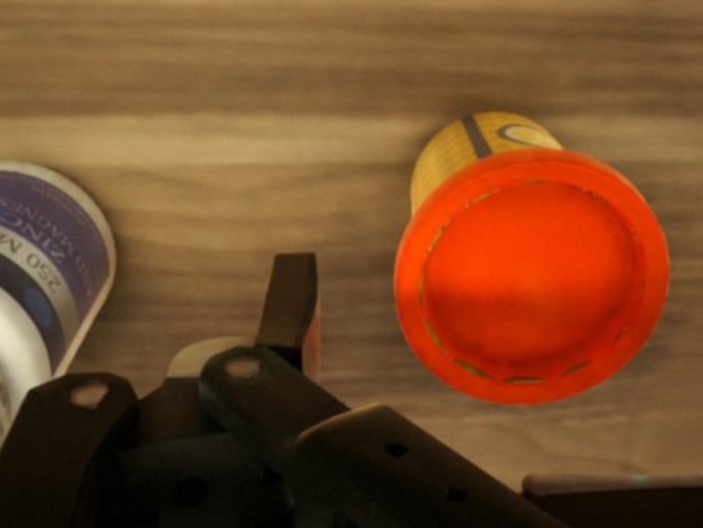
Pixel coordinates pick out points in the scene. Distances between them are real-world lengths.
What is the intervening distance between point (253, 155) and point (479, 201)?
0.224 ft

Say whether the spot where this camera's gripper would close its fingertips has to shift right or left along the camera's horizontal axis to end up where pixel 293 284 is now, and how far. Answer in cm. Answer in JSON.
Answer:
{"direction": "left", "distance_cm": 4.3}

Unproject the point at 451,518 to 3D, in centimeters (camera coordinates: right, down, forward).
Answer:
(0.9, 2.3, 8.2)

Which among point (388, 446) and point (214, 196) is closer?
point (388, 446)

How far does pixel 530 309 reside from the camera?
0.577 ft

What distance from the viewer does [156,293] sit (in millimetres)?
230

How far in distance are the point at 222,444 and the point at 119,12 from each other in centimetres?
12.4

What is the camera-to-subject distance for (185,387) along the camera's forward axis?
120 millimetres

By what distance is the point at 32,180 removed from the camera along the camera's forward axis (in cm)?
20.5

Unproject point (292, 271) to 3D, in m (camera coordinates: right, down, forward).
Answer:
(-0.010, 0.001, 0.147)

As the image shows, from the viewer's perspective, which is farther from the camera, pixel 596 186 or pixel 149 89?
pixel 149 89

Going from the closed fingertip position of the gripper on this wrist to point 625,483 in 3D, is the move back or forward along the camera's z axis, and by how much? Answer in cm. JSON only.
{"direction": "back", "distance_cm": 7.3}

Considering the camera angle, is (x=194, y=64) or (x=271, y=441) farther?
(x=194, y=64)

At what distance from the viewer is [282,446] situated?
99 millimetres

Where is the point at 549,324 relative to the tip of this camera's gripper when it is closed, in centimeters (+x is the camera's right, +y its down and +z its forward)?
(0.5, 1.0, 0.7)

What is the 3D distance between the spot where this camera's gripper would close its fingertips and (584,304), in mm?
14

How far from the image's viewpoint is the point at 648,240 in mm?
164

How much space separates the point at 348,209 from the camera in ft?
0.724

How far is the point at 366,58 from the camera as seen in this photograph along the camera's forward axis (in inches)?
8.10

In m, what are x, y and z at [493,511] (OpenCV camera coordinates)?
(0.013, 0.022, 0.082)

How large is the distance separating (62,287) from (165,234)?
0.136 ft

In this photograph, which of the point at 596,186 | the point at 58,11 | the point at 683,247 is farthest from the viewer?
the point at 683,247

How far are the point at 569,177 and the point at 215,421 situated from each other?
80 mm

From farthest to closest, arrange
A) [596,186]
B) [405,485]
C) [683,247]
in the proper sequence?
[683,247] > [596,186] > [405,485]

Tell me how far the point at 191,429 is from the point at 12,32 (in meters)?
0.130

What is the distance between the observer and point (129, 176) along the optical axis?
21.7 cm

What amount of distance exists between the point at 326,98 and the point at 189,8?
3.6cm
